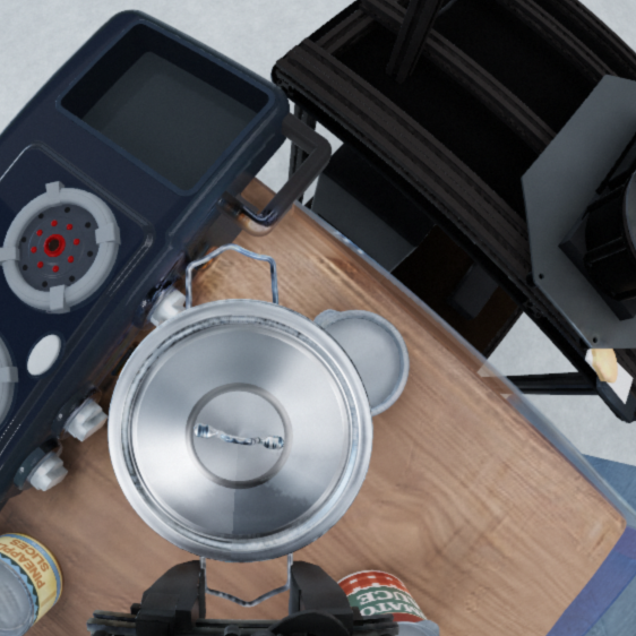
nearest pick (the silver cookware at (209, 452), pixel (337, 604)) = Pixel (337, 604)
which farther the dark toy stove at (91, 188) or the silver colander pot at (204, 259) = The dark toy stove
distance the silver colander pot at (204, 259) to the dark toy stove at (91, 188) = 15.5 centimeters
